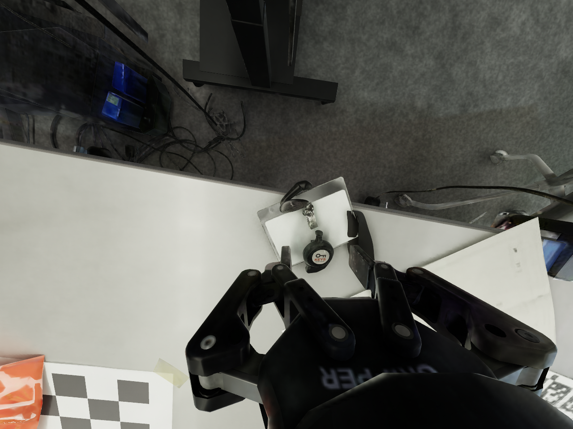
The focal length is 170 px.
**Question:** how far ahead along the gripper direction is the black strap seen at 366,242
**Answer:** around 0.5 inches

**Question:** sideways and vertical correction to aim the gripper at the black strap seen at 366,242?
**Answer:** 2.1 inches to the right, 0.2 inches up

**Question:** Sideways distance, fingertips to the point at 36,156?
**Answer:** 10.5 inches to the left

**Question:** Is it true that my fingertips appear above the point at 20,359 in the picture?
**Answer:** yes

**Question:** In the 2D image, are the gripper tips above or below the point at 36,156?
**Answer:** below

